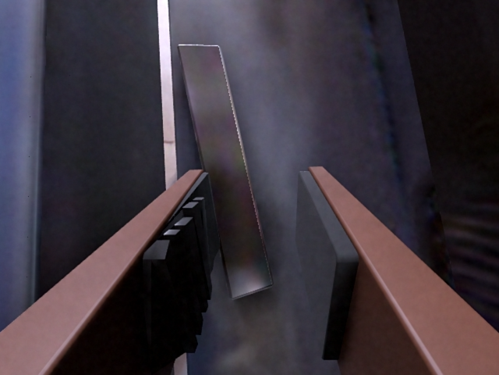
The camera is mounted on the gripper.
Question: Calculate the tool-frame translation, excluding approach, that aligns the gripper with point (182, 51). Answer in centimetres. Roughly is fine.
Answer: 3 cm to the left, 5 cm up

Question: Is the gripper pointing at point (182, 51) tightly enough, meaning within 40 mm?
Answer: no

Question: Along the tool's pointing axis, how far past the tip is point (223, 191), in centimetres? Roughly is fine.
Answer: 1 cm

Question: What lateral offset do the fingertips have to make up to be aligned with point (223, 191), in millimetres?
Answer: 13 mm to the left

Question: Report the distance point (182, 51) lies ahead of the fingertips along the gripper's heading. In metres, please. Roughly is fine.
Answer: 0.04 m

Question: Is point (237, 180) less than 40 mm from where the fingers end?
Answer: yes

